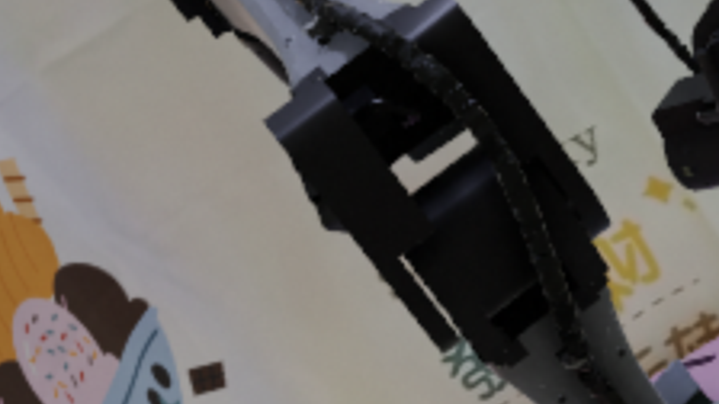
Q: Estimate, in the real 3D scene, the distance from pixel (428, 101) to pixel (450, 286).
A: Approx. 8.2 centimetres.
Q: Give the depth of pixel (402, 270) relative to the camera.
A: Approx. 65.1 centimetres.
Q: Depth reading at pixel (595, 335)?
A: Approx. 69.0 centimetres.
Q: Estimate depth: pixel (450, 286).
A: Approx. 65.5 centimetres.
